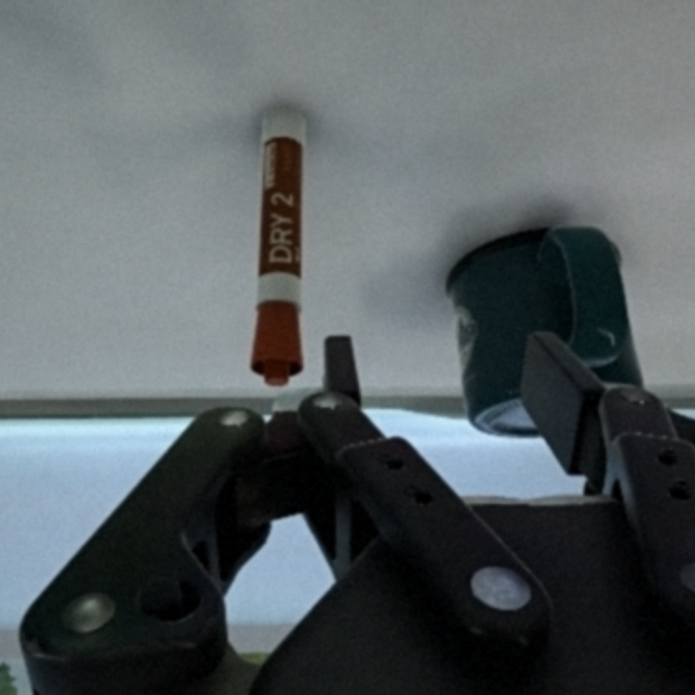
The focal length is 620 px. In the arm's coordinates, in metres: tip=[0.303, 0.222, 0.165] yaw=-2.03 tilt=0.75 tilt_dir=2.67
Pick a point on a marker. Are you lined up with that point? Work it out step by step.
Marker: at (282, 203)
Where the gripper would land if lowered vertically: (404, 32)
Gap right in the picture ≈ -0.045 m
Gap up in the picture ≈ -0.035 m
Picture right, in the arm's axes = (cos(yaw), sin(yaw)) = (cos(-2.03), sin(-2.03)) = (-0.443, -0.896)
Picture up, in the arm's axes = (-sin(yaw), cos(yaw)) = (0.896, -0.443)
Move = gap right × picture right + gap up × picture up = -0.045 × (-0.443, -0.896) + (-0.035) × (0.896, -0.443) = (-0.011, 0.056) m
Target = tip + move = (0.303, 0.222) + (-0.011, 0.056) = (0.292, 0.278) m
Length of the move = √((-0.011)² + 0.056²) = 0.057 m
Lined up (within 0.02 m)? 0.057 ≥ 0.02, so no
